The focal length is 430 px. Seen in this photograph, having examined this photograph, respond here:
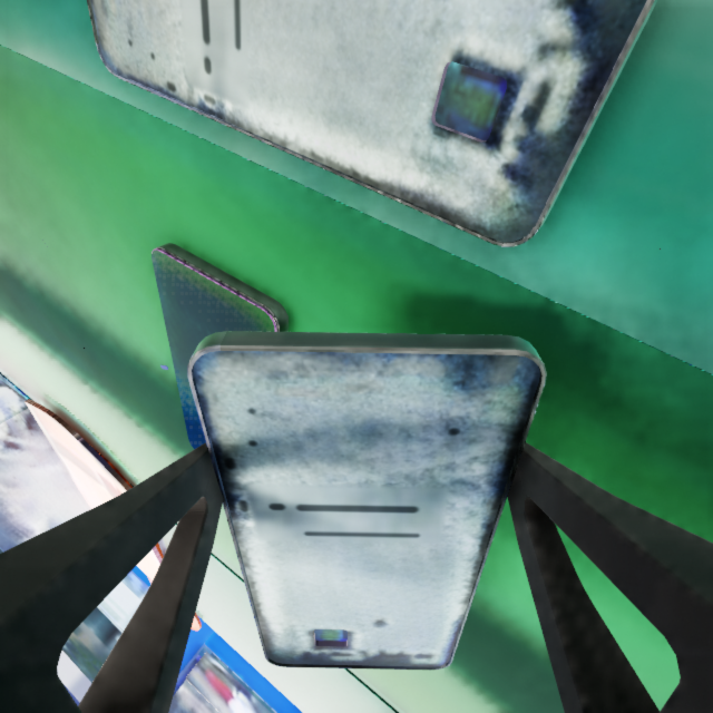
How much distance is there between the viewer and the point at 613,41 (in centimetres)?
7.9

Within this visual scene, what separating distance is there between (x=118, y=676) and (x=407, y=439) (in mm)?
75

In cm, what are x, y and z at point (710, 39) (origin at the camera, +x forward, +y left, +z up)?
(7.7, -6.3, 5.7)

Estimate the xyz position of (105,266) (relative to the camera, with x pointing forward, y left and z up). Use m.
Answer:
(0.255, 0.149, 0.053)

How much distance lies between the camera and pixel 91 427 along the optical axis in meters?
0.477

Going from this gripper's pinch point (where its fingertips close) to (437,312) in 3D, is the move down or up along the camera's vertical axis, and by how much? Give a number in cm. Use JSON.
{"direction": "up", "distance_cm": 4.2}

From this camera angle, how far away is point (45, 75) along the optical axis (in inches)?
7.46

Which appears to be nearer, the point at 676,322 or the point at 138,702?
the point at 138,702

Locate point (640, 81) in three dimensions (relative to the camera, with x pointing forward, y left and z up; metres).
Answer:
(0.085, -0.056, 0.054)

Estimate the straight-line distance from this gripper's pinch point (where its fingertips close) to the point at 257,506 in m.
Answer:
0.033

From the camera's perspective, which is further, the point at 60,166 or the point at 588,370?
the point at 60,166

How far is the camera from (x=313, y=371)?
3.62 inches

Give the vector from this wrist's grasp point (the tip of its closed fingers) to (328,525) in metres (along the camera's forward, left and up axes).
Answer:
(0.007, 0.010, -0.021)

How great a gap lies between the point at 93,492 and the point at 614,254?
2.243 feet

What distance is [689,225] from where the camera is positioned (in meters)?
0.092

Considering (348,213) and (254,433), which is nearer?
(254,433)

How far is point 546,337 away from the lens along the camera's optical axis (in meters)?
0.125

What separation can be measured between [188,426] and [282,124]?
0.218 metres

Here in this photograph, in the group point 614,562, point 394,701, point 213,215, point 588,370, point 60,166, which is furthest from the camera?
point 394,701

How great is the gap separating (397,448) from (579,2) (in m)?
0.096

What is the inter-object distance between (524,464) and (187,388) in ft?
0.685

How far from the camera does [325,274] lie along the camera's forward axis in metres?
0.160

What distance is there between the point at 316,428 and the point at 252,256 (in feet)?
0.332

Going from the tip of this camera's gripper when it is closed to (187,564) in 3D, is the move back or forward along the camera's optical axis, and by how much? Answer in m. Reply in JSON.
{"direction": "back", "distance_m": 0.020}

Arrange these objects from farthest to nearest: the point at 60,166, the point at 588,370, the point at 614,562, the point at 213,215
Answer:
the point at 60,166 > the point at 213,215 > the point at 588,370 > the point at 614,562

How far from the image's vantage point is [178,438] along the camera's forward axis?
1.120ft

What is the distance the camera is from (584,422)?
133 mm
